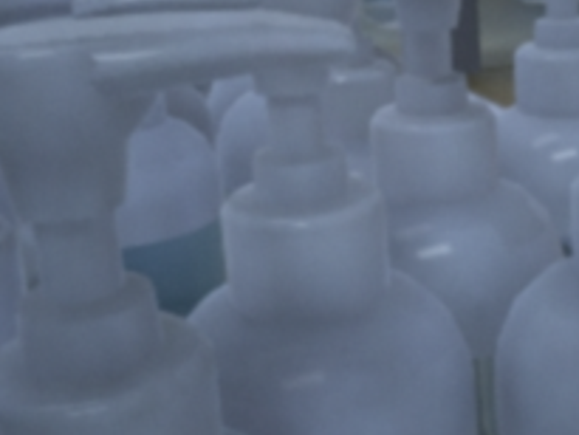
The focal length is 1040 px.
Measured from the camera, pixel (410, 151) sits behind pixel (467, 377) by 1.5 inches.
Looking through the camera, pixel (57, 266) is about 4.5 inches away.
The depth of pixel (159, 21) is 4.4 inches.
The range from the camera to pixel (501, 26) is 27.6 inches.
